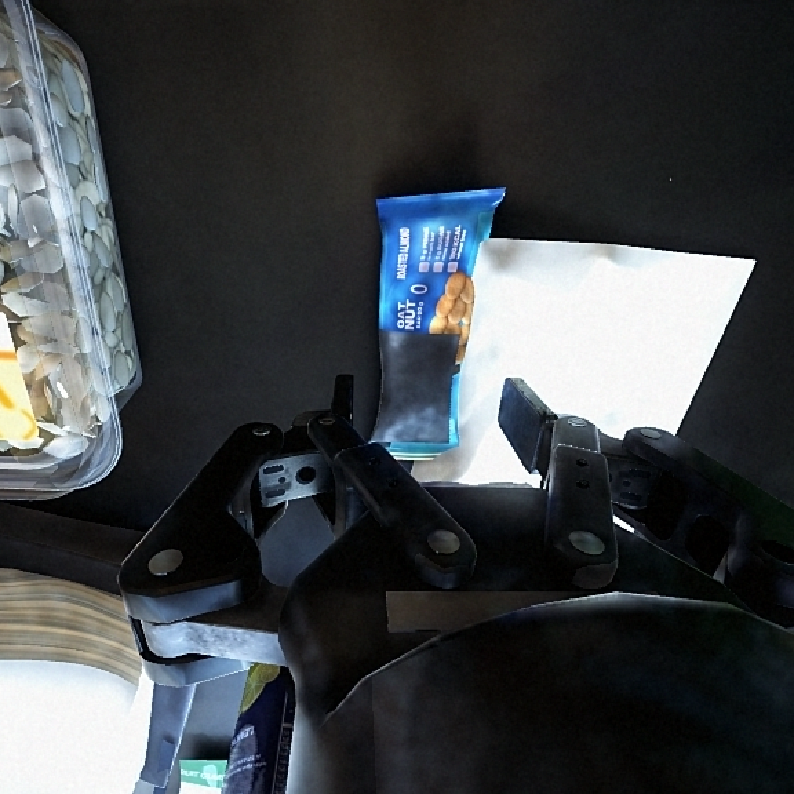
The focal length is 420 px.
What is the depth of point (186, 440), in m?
0.236
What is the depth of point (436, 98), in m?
0.172
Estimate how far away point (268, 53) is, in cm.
16.5
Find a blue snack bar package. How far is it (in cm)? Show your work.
Position in the image: (411, 403)
Edges: (431, 458), (440, 193)
Span in the image = √((440 - 431)² + (458 - 193)²) = 265 px
Real span ≈ 13.3 cm
Distance = focal length × real span / span in the image = 420 × 13.3 / 265 = 21.1 cm
